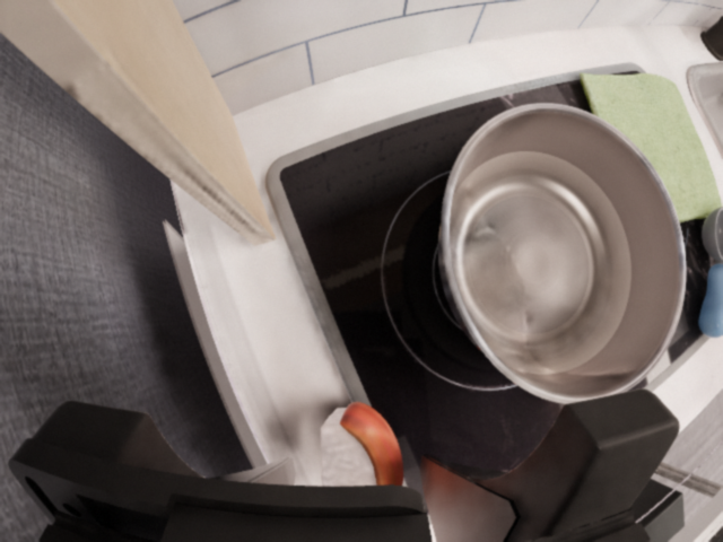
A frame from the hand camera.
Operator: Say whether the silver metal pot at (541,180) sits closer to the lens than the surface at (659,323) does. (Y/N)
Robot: N.
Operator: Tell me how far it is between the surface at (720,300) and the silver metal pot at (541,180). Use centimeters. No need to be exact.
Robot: 14 centimeters.
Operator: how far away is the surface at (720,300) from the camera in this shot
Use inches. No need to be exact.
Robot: 6 inches.
